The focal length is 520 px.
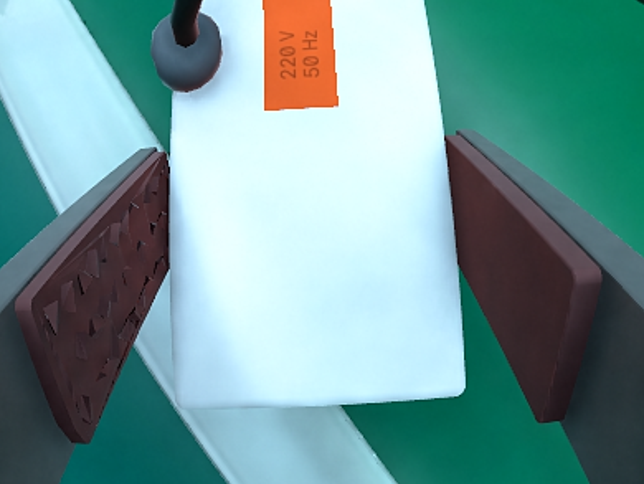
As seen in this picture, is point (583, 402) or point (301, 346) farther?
point (301, 346)

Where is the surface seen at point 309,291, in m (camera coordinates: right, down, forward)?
(-0.002, 0.008, 0.085)

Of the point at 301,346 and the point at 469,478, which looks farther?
the point at 469,478

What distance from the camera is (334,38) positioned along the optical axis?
0.307ft

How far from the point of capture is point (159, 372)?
14.2cm

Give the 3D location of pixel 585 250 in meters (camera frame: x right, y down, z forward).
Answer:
(0.026, 0.000, 0.047)

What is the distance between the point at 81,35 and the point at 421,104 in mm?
139

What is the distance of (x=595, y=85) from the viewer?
0.573ft

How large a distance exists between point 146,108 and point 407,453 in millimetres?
140

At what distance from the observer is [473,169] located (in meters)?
0.074

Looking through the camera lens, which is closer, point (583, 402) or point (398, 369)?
point (583, 402)

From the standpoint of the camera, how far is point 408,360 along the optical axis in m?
0.083

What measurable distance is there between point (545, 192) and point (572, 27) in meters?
0.161

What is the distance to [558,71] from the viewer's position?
0.175 meters

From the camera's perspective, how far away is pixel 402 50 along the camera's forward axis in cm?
9.3

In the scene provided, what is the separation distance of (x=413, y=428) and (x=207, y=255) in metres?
0.093

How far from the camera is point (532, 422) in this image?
148 mm
